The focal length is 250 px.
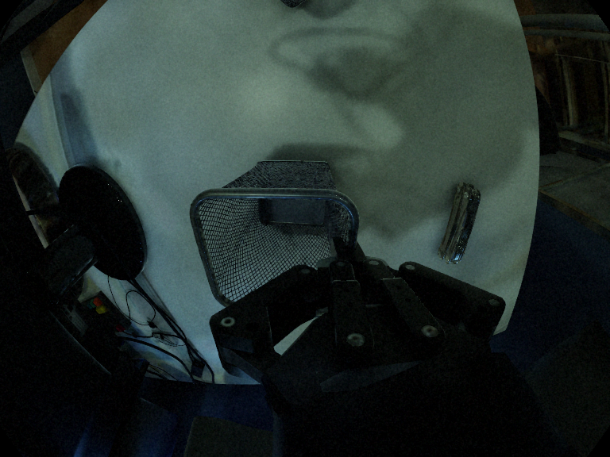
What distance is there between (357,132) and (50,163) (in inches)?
18.51

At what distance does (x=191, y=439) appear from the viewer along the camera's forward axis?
1.025 ft

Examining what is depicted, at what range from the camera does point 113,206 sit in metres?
0.26

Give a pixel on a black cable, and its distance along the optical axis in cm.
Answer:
(198, 355), 46.1 cm

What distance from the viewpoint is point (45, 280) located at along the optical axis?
0.17 meters

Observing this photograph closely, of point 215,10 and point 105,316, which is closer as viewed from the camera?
point 215,10

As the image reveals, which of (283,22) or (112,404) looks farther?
(112,404)

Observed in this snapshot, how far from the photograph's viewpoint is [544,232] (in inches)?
20.19

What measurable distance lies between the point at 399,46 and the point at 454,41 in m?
0.06

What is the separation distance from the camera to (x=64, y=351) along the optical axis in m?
0.19

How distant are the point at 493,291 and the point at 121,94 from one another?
0.60 meters

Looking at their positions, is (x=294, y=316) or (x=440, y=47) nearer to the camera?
(x=294, y=316)

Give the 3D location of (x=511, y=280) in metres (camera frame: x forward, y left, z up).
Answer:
(0.309, -0.343, -0.086)

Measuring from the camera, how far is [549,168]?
432 millimetres

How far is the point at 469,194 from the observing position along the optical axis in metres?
0.22

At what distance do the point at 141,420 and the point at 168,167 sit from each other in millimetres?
555

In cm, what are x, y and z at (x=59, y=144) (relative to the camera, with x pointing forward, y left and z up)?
(23.2, 37.0, 12.8)

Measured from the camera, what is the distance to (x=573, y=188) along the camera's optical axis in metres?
0.31
